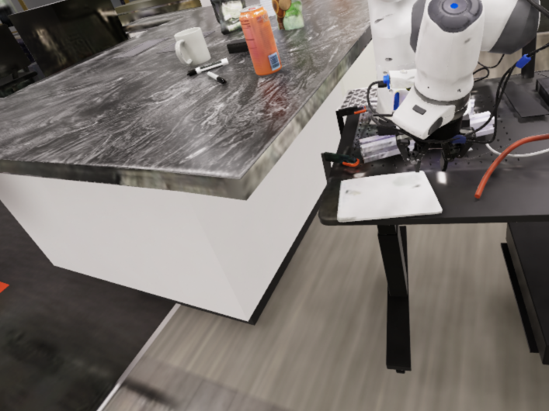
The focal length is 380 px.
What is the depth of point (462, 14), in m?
0.49
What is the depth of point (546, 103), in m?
0.97
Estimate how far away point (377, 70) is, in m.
0.90
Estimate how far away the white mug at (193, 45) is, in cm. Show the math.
Physical span ≈ 10.1 cm
Endpoints: (175, 52), (205, 42)
Span in pixels = √((205 - 175)² + (52 - 42)²) = 32 px
Distance = focal length · physical span / span in pixels = 380 · 10.1 / 32 = 119.9 cm
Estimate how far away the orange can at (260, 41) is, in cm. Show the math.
Physical span ≈ 16.4 cm
Endpoints: (250, 6), (271, 75)
Span in pixels = √((271 - 250)² + (75 - 6)²) = 72 px
Distance = focal length · physical span / span in pixels = 380 · 16.4 / 72 = 86.6 cm
